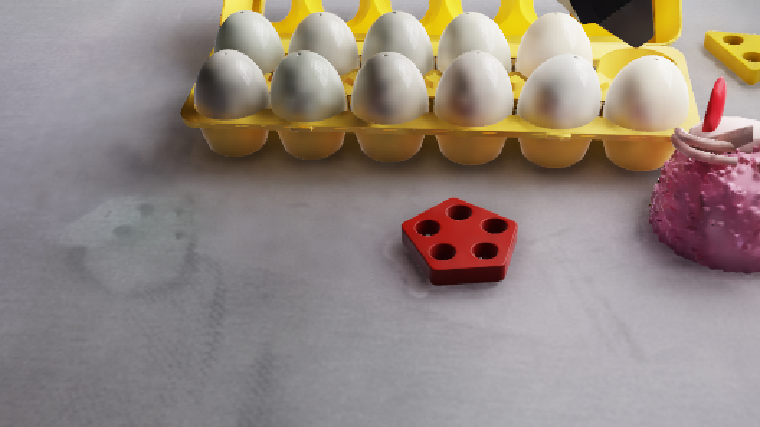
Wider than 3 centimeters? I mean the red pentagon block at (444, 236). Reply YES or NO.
YES.
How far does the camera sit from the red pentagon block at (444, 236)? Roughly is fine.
Looks like 46 centimeters.
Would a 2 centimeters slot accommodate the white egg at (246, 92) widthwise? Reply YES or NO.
NO.
